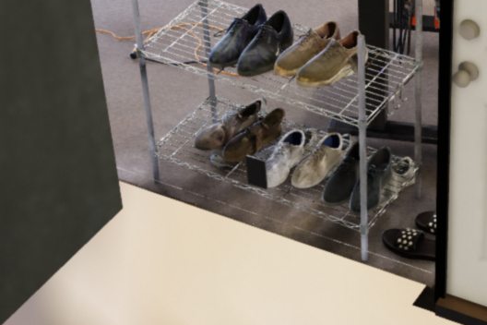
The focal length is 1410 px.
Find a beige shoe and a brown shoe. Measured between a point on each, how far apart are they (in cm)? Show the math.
Beige shoe: pixel (314, 161), depth: about 492.9 cm
Brown shoe: pixel (262, 128), depth: about 506.1 cm
Gap across the image: about 22.0 cm
Depth gap = 506.1 - 492.9 = 13.2 cm
Distance = sqrt(gap across the image^2 + depth gap^2) = sqrt(22.0^2 + 13.2^2) = 25.7 cm
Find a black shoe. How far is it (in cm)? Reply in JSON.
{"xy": [257, 53], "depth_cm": 469.9}
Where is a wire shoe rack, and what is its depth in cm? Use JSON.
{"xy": [140, 55], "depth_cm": 489.2}
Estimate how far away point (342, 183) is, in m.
4.84
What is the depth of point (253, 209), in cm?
509.1
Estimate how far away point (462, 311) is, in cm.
456.3
